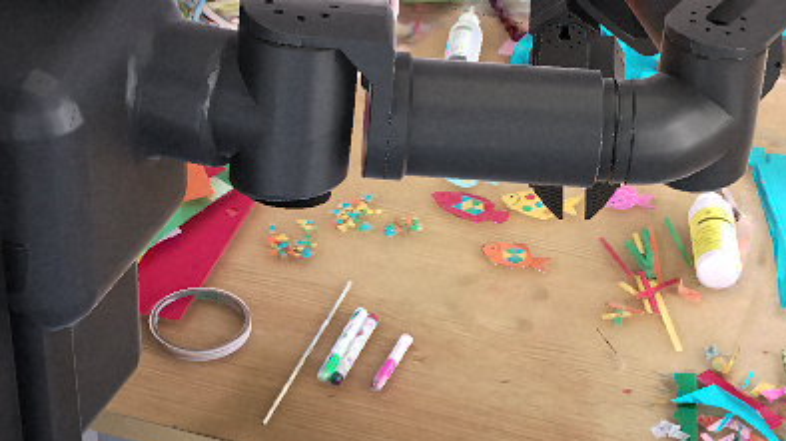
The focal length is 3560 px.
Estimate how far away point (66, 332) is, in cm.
258.8
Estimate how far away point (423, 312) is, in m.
3.052
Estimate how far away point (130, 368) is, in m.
2.723
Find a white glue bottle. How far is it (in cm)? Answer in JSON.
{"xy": [703, 220], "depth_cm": 309.2}
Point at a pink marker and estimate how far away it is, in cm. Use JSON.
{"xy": [392, 358], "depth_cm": 298.9}
